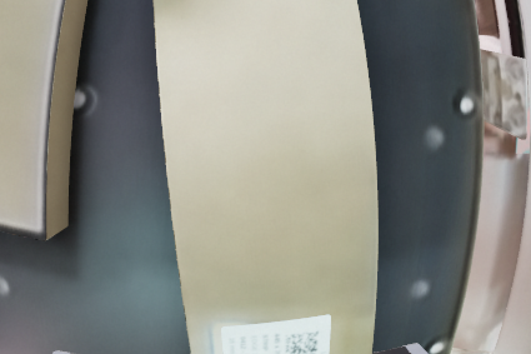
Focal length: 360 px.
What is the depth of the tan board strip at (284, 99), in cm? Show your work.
Physical size ≈ 7.1 cm
Opposite edges: (161, 111), (370, 92)
Size in pixels = √((370 - 161)² + (111 - 92)²) = 210 px
Distance = focal length · physical size / size in pixels = 360 · 7.1 / 210 = 12.2 cm
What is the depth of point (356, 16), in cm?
11.3
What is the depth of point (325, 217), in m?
0.11
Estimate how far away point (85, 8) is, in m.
0.13
